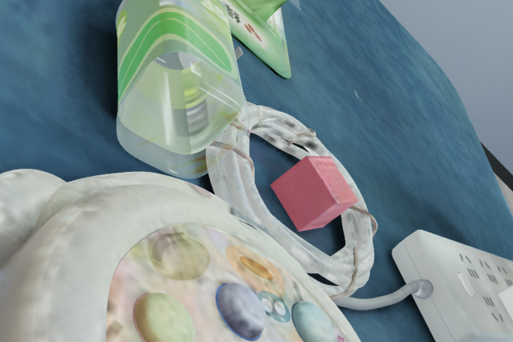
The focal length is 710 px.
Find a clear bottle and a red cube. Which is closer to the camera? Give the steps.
Clear bottle: pixel (197, 106), depth ≈ 33.1 cm
Red cube: pixel (306, 197), depth ≈ 44.1 cm
Comparison: 33.1 < 44.1
Closer to the camera: clear bottle
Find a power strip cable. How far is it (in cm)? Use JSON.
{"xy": [346, 303], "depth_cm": 42.5}
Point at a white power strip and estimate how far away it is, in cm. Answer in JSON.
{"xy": [446, 278], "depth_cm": 51.4}
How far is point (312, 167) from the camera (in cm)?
43.7
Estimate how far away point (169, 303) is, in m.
0.228
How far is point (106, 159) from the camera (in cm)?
33.7
